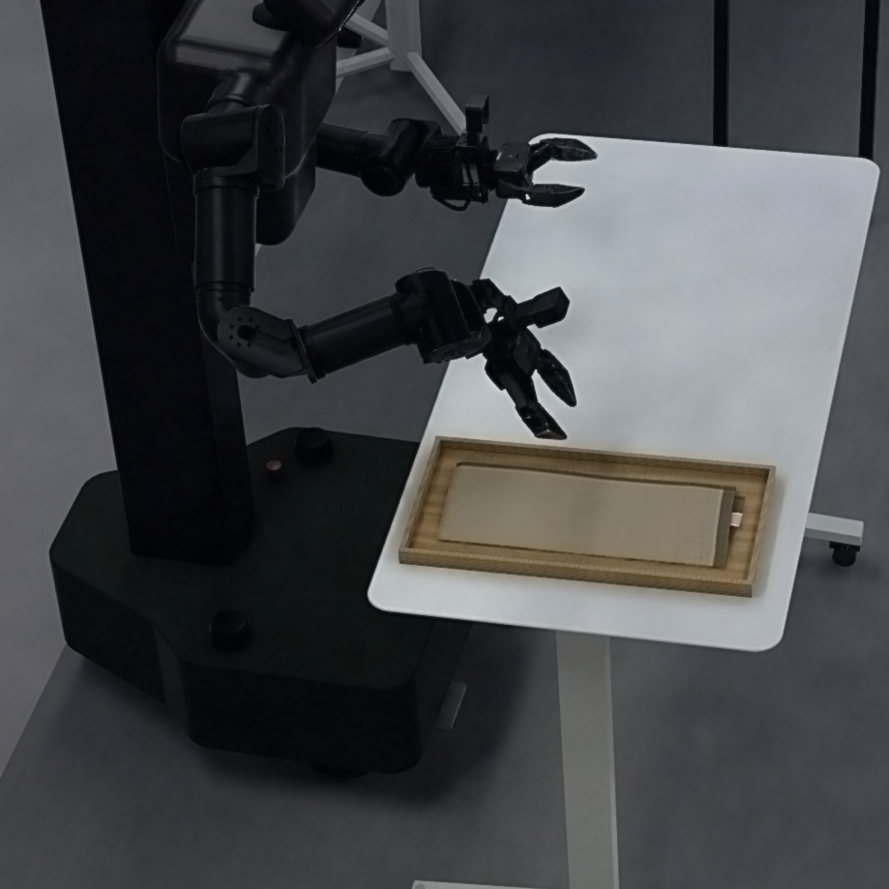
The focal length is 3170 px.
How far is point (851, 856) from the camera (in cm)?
514.3
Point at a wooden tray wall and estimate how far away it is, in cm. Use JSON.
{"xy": [534, 569], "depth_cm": 451.0}
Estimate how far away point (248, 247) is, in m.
4.44
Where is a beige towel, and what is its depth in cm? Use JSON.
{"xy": [624, 512], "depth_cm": 458.6}
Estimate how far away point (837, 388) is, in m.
6.07
